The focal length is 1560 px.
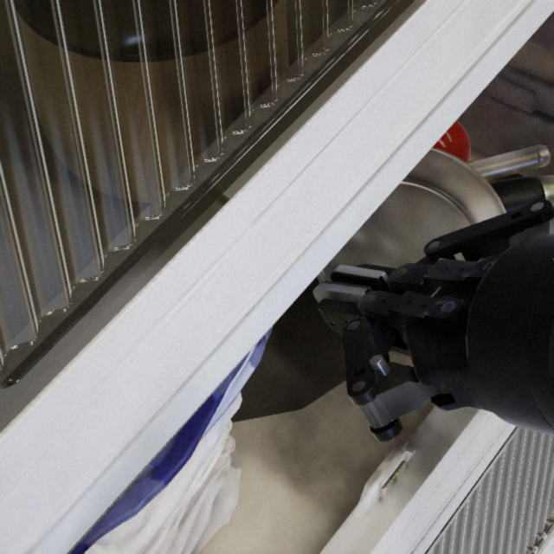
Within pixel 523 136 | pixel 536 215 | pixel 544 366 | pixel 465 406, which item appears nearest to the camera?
pixel 544 366

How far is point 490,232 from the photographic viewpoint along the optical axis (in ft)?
2.124

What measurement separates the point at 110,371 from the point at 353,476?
13.17 inches

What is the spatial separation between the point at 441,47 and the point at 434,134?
0.032 meters

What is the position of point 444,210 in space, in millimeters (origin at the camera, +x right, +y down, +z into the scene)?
(79, -31, 737)

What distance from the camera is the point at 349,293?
2.191 ft

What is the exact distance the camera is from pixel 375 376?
0.602m

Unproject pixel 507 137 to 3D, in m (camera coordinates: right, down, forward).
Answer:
(0.118, -0.072, 0.801)

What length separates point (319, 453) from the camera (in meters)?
0.698

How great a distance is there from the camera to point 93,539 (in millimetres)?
566

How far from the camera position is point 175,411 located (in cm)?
40.8

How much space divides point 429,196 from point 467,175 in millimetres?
24

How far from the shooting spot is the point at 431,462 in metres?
0.648

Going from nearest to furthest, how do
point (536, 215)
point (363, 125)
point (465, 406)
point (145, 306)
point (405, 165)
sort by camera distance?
point (145, 306) → point (363, 125) → point (405, 165) → point (465, 406) → point (536, 215)

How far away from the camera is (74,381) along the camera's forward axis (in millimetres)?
357

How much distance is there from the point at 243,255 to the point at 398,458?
254mm

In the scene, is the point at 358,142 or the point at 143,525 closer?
the point at 358,142

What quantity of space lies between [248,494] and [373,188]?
26.3cm

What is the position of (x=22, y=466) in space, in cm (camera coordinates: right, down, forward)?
(-5.8, 4.3, 35.4)

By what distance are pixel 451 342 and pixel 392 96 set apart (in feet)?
0.577

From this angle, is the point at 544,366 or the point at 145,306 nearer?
the point at 145,306

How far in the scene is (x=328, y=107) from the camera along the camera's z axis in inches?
16.06

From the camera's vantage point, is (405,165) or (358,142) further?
(405,165)
